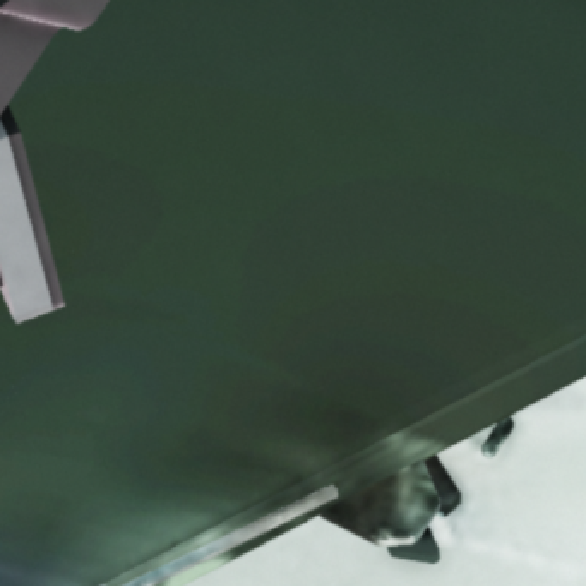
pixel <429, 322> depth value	1.14 meters
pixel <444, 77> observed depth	1.22 meters
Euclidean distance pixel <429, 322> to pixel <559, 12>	0.17 meters
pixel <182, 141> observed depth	1.21 meters
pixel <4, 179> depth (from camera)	0.37 meters
